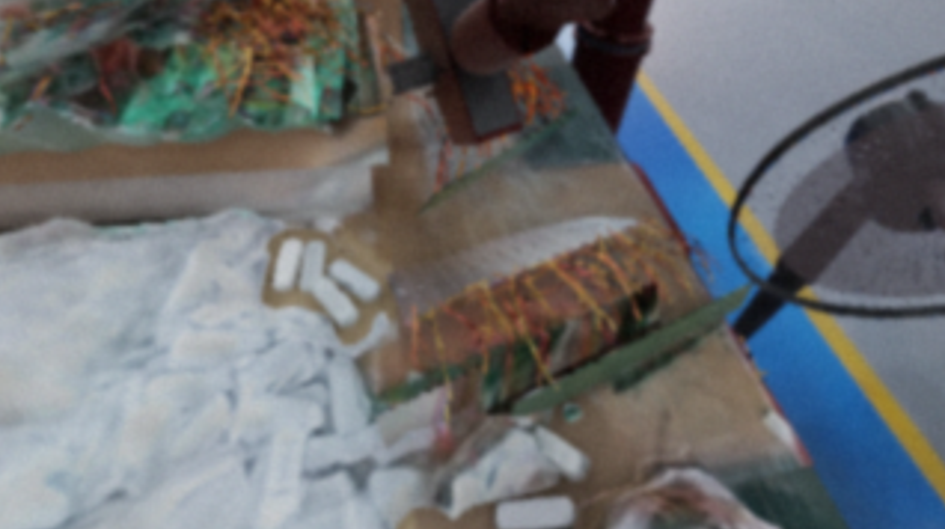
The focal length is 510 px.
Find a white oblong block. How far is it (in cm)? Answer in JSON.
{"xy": [548, 509], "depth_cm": 35.1}
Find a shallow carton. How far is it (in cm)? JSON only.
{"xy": [310, 194], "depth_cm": 52.9}
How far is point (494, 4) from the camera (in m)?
0.281
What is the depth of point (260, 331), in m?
0.400
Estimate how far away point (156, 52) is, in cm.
41.5
